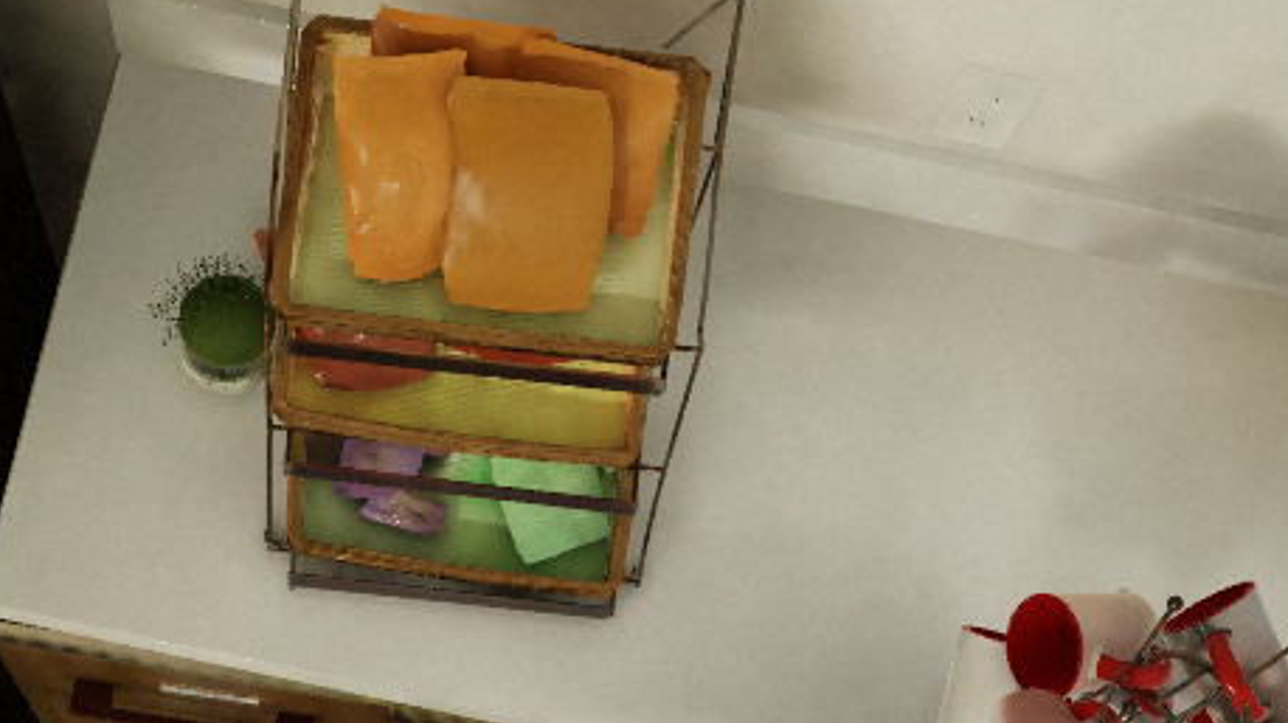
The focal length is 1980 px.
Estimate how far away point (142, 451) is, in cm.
177.3
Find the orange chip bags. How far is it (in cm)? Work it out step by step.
Position in the image: (493, 223)
Endpoints: (518, 311), (534, 81)
Apparent size = sqrt((534 - 518)**2 + (311 - 81)**2) = 231 px
Actual size ~ 17.2 cm
Depth = focal length * actual size / apparent size = 1980 * 17.2 / 231 = 147.4 cm
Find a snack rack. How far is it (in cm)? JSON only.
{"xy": [288, 54], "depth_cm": 140.5}
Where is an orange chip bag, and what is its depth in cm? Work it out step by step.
Position in the image: (397, 209)
Endpoints: (399, 56), (409, 278)
Apparent size = sqrt((409 - 399)**2 + (278 - 56)**2) = 222 px
Actual size ~ 16.4 cm
Depth = focal length * actual size / apparent size = 1980 * 16.4 / 222 = 146.3 cm
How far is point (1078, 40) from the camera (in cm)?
171.3
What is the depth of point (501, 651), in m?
1.781
